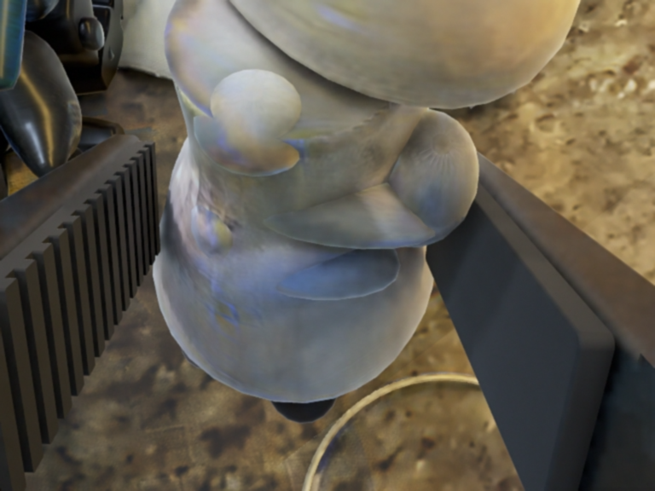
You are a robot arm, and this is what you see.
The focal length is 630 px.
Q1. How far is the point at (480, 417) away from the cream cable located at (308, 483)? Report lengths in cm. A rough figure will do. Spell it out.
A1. seven centimetres

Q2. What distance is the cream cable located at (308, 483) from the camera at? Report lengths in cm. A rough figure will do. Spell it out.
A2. twenty-two centimetres

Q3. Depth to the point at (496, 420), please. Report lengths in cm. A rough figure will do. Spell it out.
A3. seven centimetres

